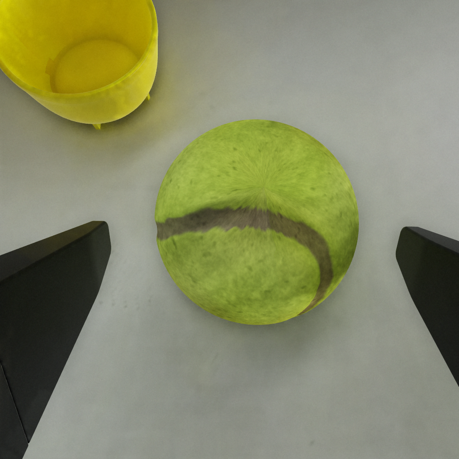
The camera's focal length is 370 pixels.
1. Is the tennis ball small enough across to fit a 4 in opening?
yes
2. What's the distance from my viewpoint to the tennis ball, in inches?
3.5 in
